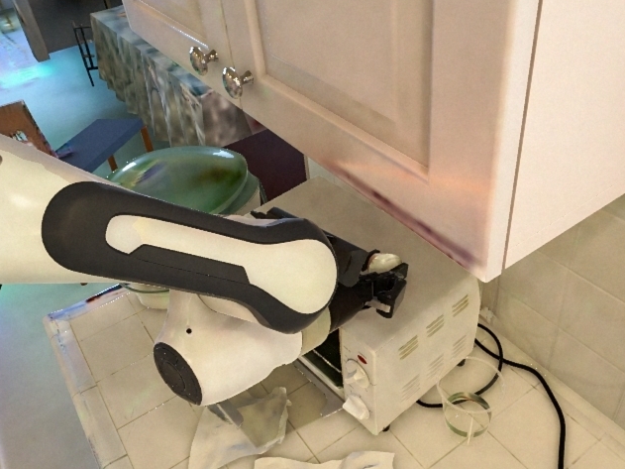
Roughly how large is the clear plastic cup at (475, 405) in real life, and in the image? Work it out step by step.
Real span ≈ 12.3 cm
Edge pixels: (464, 356), (483, 440)
Span in the image = √((483 - 464)² + (440 - 356)²) = 86 px
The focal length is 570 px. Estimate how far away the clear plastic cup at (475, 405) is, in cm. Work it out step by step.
Depth = focal length · real span / span in the image = 570 · 12.3 / 86 = 81.5 cm
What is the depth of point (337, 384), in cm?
87.1
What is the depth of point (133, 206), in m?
0.392
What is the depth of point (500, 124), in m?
0.334
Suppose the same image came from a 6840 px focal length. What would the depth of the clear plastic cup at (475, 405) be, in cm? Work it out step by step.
Depth = focal length · real span / span in the image = 6840 · 12.3 / 86 = 978.3 cm
